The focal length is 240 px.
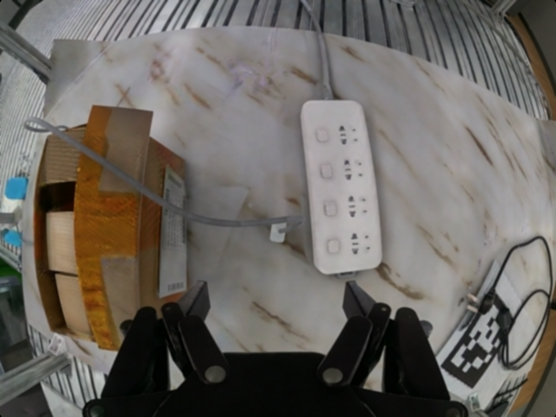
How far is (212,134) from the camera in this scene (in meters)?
0.293

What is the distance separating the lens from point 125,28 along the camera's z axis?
1.040ft

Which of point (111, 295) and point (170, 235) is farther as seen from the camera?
point (170, 235)

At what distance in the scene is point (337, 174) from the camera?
25.9 centimetres

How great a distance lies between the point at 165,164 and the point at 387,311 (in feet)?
0.767

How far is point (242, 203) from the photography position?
285 mm

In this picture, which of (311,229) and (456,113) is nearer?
(311,229)

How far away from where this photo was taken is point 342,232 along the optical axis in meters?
0.253

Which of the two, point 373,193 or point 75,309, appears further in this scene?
point 373,193

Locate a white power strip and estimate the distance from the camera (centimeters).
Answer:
(354, 189), 25.7 centimeters

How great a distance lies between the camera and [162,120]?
0.295 m

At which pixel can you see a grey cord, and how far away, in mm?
(208, 221), 146 mm

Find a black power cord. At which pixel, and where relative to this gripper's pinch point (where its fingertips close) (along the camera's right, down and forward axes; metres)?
(482,308), offset (0.293, 0.091, 0.079)

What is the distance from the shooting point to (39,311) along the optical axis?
26.7 centimetres

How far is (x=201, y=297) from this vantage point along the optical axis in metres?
0.123

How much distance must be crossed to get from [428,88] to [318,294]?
361 millimetres

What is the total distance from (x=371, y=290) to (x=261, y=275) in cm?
14.1

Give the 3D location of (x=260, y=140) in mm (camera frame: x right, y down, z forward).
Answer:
(-22, -85, 292)

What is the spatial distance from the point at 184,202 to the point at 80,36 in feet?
2.165

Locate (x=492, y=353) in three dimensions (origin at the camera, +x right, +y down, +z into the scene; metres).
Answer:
(0.406, 0.275, 0.259)
